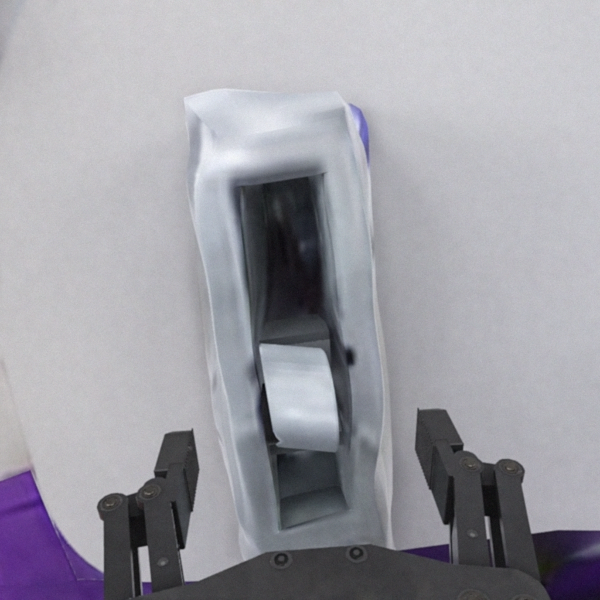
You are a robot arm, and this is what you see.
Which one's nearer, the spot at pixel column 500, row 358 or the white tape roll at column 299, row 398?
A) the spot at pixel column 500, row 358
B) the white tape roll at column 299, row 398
B) the white tape roll at column 299, row 398

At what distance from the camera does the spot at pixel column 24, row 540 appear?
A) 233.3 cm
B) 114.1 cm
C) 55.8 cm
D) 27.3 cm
D) 27.3 cm

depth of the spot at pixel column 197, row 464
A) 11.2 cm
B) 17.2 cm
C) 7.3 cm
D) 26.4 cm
B) 17.2 cm

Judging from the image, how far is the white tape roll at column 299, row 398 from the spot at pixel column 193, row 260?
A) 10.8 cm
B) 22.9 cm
A) 10.8 cm

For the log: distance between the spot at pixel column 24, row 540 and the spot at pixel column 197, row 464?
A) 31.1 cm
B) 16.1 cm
B) 16.1 cm

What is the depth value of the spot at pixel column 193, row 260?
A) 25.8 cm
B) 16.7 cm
A) 25.8 cm

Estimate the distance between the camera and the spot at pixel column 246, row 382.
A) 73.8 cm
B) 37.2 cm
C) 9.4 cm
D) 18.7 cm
D) 18.7 cm

